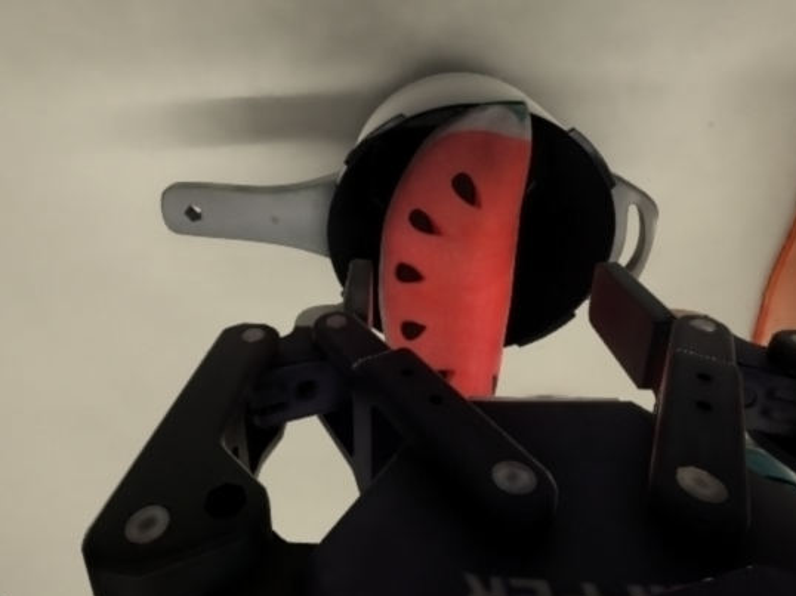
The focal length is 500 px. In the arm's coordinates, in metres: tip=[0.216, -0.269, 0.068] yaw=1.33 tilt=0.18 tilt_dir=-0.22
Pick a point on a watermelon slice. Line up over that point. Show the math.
Watermelon slice: at (475, 156)
Where the gripper would land: (474, 267)
Error right in the image ~ 0.000 m
Error up in the image ~ 0.035 m
Image right, in the arm's axes = (cos(yaw), sin(yaw)) = (cos(1.33), sin(1.33)) = (0.238, 0.971)
Image up, in the arm's axes = (-sin(yaw), cos(yaw)) = (-0.971, 0.238)
Move = error right * image right + error up * image up = 0.000 * (0.238, 0.971) + 0.035 * (-0.971, 0.238) = (-0.034, 0.008) m
Goal = tip + move = (0.216, -0.269) + (-0.034, 0.008) = (0.182, -0.261) m
Distance to move = sqrt((-0.034)**2 + 0.008**2) = 0.035 m
Already lined up (within 0.02 m)? 0.035 >= 0.02, so no
